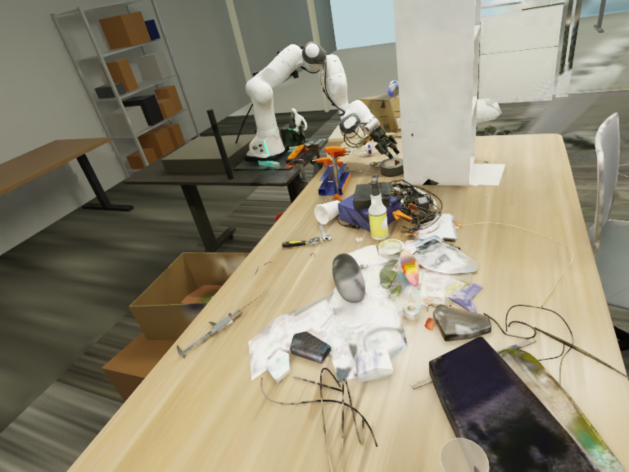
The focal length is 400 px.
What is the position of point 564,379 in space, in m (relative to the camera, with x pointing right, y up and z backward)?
(0.594, -0.341, -0.950)

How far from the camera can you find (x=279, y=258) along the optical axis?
1592mm

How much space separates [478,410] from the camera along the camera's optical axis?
873mm

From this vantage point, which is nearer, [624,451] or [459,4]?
[624,451]

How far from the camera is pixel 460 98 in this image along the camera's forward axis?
5.318ft

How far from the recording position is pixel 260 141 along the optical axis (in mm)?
2181

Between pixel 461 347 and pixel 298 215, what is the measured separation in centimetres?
103.4

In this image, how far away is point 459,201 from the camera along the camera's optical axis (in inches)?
67.46

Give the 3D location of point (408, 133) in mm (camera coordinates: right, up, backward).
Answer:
(419, 455, -1785)

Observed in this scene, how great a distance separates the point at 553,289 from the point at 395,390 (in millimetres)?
583

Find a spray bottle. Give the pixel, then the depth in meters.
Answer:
[377, 229], 1.548 meters

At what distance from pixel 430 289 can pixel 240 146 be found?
151.1 cm

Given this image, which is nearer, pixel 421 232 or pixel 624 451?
pixel 624 451

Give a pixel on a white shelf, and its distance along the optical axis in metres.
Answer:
(451,47), 1.533 metres

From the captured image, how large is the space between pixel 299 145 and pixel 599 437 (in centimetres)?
195.6

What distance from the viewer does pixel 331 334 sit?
47.19 inches

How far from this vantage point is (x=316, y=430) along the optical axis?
37.55 inches

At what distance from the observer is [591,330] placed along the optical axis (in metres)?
1.051

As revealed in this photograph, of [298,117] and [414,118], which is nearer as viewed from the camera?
[414,118]
